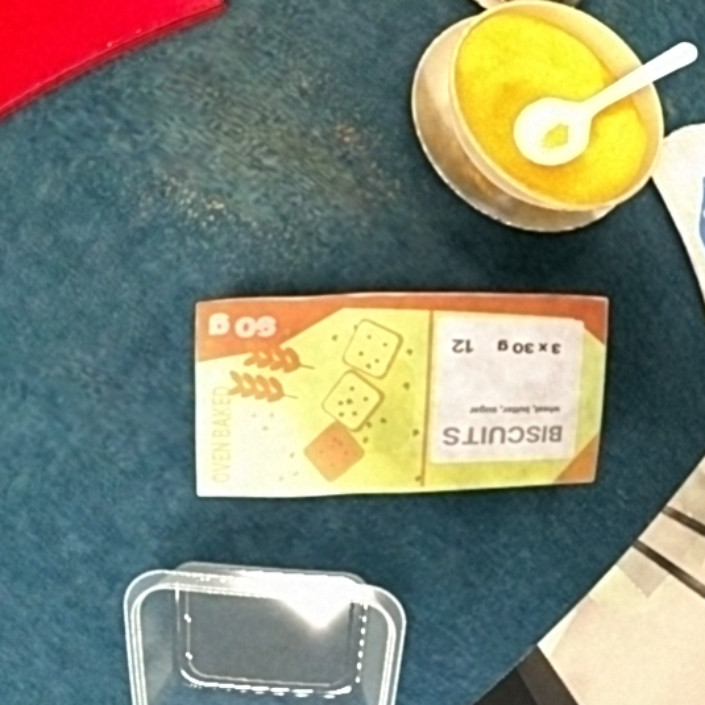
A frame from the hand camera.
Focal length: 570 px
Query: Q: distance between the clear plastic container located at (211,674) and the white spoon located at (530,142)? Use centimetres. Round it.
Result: 36 centimetres
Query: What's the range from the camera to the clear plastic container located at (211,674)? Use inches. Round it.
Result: 12 inches
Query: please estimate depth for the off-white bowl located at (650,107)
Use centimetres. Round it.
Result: 26 centimetres
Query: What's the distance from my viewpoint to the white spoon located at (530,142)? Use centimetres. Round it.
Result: 27 centimetres
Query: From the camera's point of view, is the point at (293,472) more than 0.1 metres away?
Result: Yes
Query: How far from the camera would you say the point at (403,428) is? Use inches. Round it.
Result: 11 inches
